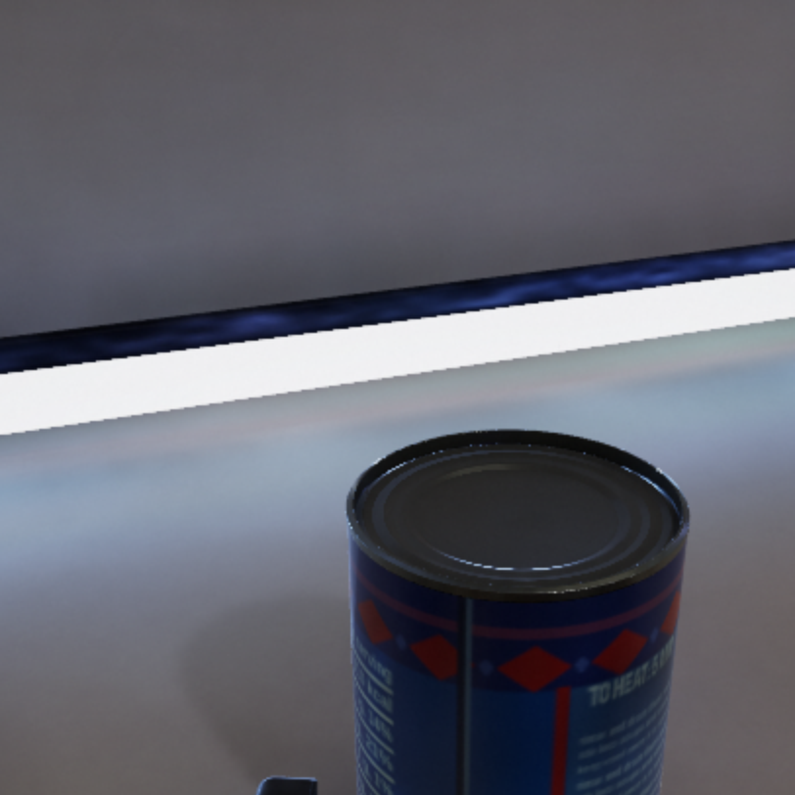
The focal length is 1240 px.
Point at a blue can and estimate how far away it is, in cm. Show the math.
Location: (504, 696)
Opposite edges: (352, 684), (671, 684)
Size in pixels = 671 - 352 = 319 px
Actual size ≈ 6.9 cm
Distance from the camera = focal length × actual size / size in pixels = 1240 × 6.9 / 319 = 26.8 cm
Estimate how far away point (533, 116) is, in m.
0.58
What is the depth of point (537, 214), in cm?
60.3
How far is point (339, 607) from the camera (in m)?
0.44
